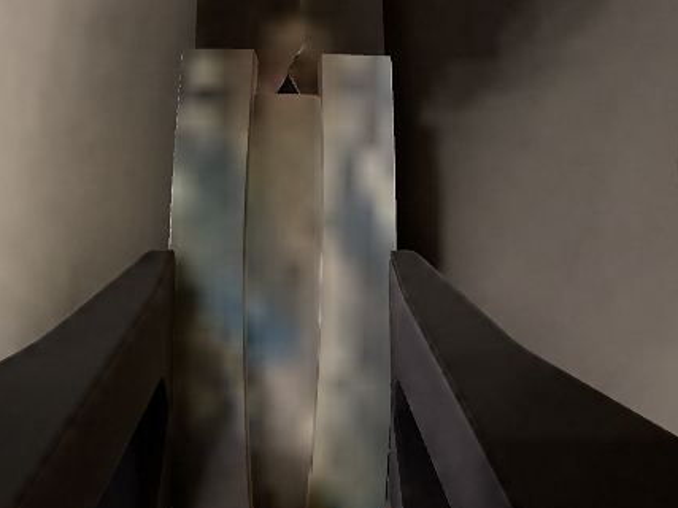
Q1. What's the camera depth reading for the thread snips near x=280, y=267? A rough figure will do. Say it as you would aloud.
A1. thirteen centimetres

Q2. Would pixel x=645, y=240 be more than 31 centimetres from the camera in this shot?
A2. no

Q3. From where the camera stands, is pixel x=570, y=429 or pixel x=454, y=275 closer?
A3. pixel x=570, y=429

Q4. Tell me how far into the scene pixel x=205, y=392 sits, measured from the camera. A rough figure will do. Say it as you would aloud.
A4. twelve centimetres

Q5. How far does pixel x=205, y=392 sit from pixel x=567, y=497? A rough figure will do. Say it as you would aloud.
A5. six centimetres

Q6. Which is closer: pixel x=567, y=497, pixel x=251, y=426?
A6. pixel x=567, y=497

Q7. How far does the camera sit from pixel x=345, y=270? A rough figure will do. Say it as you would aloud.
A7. thirteen centimetres

